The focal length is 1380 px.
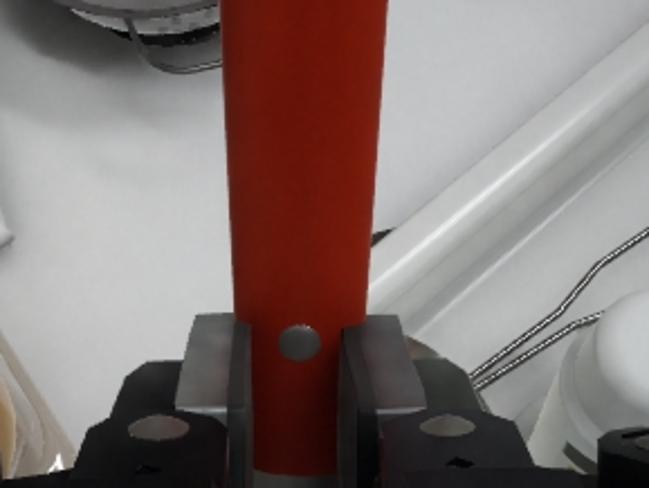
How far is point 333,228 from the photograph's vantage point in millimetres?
148

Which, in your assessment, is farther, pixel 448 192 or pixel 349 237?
pixel 448 192

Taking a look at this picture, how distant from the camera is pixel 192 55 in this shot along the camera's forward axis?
1.368ft

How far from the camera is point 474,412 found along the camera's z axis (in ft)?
0.408

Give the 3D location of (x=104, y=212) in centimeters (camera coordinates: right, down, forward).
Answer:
(-6.2, -0.9, 38.6)

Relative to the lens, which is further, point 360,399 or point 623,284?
point 623,284

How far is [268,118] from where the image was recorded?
0.142 metres

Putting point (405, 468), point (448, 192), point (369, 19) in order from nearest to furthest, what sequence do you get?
1. point (405, 468)
2. point (369, 19)
3. point (448, 192)

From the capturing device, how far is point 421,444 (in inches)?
4.58

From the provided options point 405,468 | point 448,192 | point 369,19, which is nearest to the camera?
point 405,468

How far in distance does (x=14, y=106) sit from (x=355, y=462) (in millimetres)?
296

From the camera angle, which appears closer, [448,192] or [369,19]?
[369,19]

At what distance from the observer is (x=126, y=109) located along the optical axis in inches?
15.96

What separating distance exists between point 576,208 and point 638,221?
0.057ft

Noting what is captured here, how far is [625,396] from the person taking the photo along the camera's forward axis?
0.277m

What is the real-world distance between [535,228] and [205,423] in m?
0.268

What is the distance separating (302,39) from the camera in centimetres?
13.7

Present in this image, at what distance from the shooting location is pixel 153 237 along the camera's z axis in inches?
15.04

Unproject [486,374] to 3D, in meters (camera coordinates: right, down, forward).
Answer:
(0.041, 0.033, 0.356)

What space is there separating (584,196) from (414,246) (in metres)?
0.065

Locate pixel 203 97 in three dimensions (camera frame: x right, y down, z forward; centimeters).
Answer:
(-3.6, -4.3, 40.8)

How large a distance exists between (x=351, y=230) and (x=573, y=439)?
161mm
